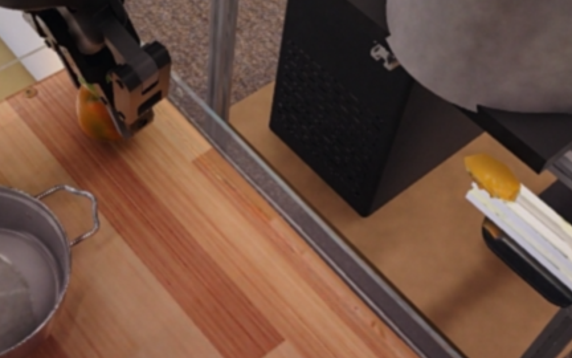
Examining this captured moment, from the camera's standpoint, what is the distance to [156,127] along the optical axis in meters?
0.489

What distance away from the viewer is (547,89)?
479 millimetres

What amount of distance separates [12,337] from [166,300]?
0.077 meters

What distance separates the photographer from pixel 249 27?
129.2cm

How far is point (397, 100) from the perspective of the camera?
0.745 meters

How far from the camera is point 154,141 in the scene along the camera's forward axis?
1.586 ft

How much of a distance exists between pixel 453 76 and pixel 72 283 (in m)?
0.242

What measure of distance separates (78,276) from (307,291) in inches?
4.66

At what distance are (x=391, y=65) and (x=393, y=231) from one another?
0.337 meters

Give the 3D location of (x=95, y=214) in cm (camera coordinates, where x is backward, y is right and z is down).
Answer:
(-42.1, -9.6, 1.8)

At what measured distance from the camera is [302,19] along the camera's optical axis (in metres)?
0.792

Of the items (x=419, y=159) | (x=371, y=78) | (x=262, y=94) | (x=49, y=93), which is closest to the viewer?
(x=49, y=93)

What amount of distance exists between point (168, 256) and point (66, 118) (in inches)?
4.38

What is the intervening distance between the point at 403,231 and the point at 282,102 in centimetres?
18.7

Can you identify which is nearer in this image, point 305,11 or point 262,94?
point 305,11

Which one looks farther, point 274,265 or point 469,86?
point 469,86

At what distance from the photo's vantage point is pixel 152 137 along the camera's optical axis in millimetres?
485

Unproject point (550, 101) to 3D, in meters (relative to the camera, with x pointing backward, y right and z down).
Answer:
(-0.486, 0.150, -0.044)

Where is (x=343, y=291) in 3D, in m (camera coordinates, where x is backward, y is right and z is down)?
(-0.440, 0.030, 0.058)

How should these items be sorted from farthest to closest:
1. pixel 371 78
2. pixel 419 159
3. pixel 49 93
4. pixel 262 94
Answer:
pixel 262 94 > pixel 419 159 > pixel 371 78 > pixel 49 93

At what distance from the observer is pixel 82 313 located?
41.6cm

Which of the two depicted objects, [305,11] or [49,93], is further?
[305,11]

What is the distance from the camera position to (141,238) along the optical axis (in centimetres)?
44.5
